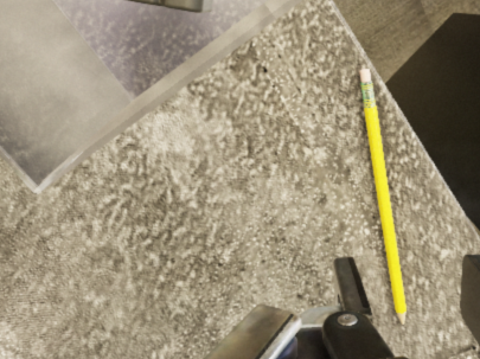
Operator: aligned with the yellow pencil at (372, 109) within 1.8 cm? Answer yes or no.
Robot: no
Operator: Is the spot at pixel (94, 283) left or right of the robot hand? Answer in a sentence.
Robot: To reach the spot at pixel (94, 283), the hand has to go left.
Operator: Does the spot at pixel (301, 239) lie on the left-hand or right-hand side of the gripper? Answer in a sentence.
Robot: Compared with the jaws, the spot at pixel (301, 239) is off to the left.
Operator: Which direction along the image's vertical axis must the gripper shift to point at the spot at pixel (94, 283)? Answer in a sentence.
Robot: Judging by the wrist camera, the tool tip reaches alignment with the spot at pixel (94, 283) by moving down.
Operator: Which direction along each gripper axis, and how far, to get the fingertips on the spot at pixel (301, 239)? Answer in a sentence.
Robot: The gripper should go 3.2 cm to the left, 5.7 cm down and 18.1 cm forward.
